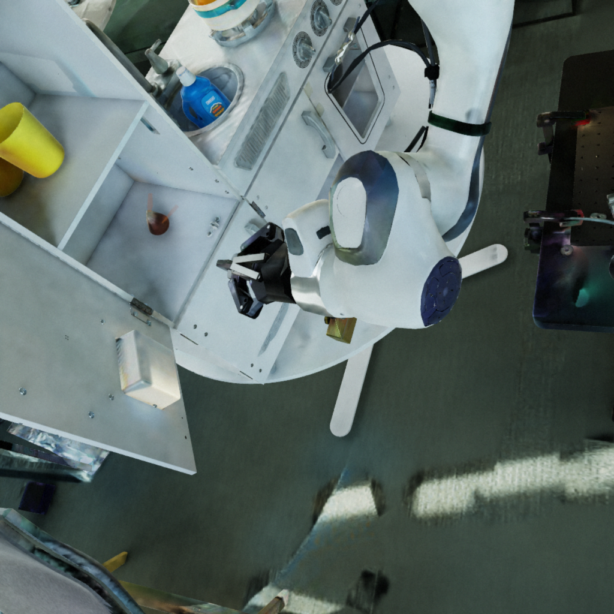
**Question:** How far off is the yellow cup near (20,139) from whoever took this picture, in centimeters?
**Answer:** 74.4

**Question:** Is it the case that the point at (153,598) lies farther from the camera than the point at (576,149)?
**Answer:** yes

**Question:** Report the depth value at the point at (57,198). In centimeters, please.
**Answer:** 78.1

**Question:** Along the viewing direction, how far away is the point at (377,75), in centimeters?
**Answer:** 123.5

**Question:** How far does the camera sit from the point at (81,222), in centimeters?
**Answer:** 105.8

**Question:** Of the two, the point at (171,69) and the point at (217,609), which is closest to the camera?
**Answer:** point at (171,69)

